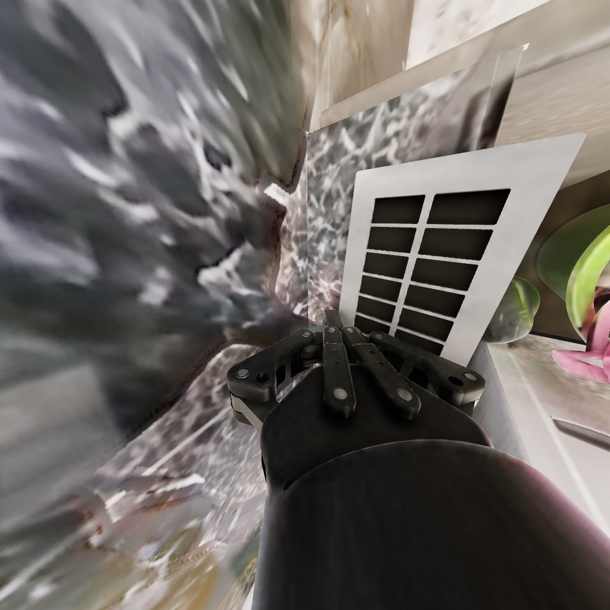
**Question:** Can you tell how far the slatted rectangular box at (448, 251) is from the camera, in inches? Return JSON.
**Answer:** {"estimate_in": 4}

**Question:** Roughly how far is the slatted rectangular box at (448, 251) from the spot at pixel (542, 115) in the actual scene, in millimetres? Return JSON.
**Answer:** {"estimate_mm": 141}

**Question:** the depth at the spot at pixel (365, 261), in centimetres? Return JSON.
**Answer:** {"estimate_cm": 14}

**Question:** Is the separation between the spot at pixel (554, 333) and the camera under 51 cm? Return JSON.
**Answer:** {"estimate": false}

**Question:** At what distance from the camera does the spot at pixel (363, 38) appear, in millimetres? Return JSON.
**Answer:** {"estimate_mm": 154}

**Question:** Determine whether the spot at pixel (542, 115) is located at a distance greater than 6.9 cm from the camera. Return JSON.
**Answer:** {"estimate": true}

